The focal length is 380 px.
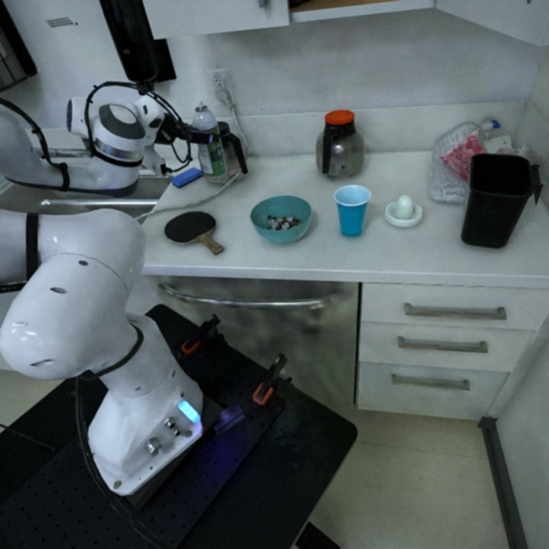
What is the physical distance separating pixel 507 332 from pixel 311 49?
1.011 meters

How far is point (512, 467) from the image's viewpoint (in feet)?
3.994

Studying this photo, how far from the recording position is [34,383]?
73.87 inches

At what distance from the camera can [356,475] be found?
1398 mm

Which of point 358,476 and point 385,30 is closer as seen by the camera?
point 385,30

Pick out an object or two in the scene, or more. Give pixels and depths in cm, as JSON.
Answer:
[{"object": "drawer", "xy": [388, 308], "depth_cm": 101.5}, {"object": "blue sponge eraser", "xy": [193, 174], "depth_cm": 136.3}, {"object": "spray can", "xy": [211, 157], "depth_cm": 101.7}, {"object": "blue plastic cup", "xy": [352, 207], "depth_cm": 95.2}, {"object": "black landfill bin", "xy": [497, 200], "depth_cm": 83.0}, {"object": "steel carafe", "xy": [338, 159], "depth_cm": 120.2}]

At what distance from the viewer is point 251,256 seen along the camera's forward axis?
1030mm

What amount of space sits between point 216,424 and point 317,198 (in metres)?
0.755

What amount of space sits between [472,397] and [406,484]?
39.7 centimetres

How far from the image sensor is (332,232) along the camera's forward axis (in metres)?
1.060

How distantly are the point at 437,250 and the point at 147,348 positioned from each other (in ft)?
2.433

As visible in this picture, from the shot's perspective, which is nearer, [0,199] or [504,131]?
[504,131]

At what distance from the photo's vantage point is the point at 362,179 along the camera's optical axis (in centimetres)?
124.1

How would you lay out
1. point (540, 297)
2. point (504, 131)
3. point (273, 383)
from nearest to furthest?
point (273, 383) → point (540, 297) → point (504, 131)

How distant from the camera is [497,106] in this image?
46.71 inches

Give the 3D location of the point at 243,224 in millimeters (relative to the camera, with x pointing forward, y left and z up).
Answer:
(1140, 94, 150)

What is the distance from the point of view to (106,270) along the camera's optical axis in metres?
0.462

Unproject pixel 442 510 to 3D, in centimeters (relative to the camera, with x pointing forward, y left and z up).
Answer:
(128.6, -57.0, -80.4)
